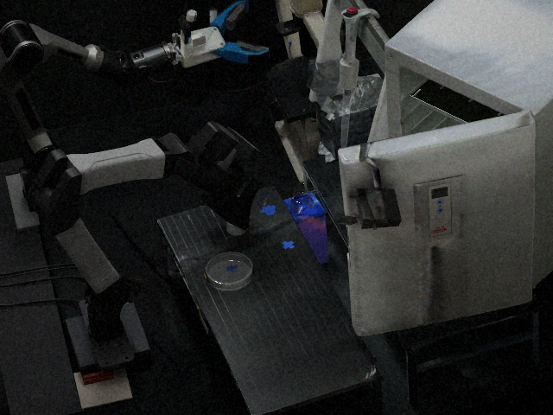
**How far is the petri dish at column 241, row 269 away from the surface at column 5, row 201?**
0.75 meters

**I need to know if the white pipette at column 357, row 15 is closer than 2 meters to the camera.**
no

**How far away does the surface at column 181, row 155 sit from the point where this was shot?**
4.20 meters

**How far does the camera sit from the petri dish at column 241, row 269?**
4.32 meters

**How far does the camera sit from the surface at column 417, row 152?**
3.87 meters

